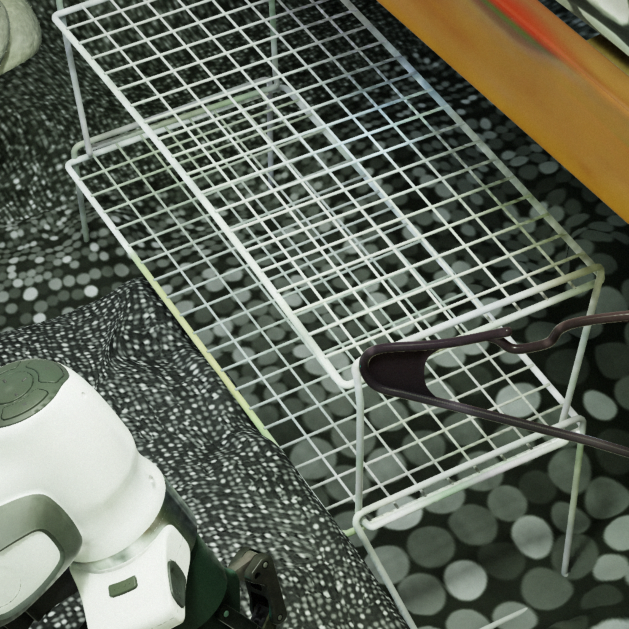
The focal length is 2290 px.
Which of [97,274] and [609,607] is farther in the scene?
[97,274]

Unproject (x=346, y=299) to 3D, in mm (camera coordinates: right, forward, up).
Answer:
(33, 2342, 15)

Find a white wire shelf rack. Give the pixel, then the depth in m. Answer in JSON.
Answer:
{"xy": [75, 161], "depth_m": 2.280}

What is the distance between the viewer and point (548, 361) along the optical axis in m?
2.247

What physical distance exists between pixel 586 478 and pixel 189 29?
0.762 m

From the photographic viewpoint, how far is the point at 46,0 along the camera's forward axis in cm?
263.1

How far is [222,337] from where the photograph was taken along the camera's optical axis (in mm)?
2295

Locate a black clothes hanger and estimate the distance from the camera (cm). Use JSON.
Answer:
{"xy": [394, 359], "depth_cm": 151.4}

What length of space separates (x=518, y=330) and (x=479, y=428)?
0.283 meters

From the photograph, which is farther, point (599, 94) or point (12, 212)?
point (12, 212)

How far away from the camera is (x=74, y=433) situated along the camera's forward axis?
1.472 meters

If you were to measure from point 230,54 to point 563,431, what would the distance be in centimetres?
116.8

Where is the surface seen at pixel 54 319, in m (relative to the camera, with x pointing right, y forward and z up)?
(-0.245, 2.158, -0.005)

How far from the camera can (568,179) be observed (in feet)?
8.053

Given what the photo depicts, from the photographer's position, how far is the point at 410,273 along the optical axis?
7.759ft

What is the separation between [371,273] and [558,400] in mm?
380

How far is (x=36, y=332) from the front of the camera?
6.955 ft

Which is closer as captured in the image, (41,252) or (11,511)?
(11,511)

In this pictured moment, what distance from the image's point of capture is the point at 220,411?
2045 millimetres
